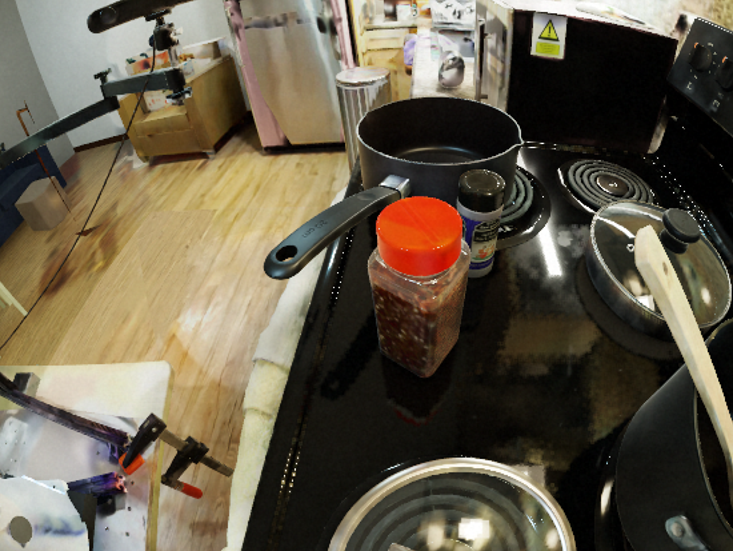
[INFO] closer: the wooden spatula at (689, 346) or the spot at pixel (169, 308): the wooden spatula at (689, 346)
[INFO] closer: the spot at pixel (415, 439) or the spot at pixel (444, 230): the spot at pixel (444, 230)
[INFO] closer: the spot at pixel (307, 424) or the spot at pixel (721, 423): the spot at pixel (721, 423)
[INFO] the spot at pixel (21, 446) camera range: 40.7 centimeters
[INFO] the spot at pixel (156, 380) depth (from camera): 52.6 centimeters
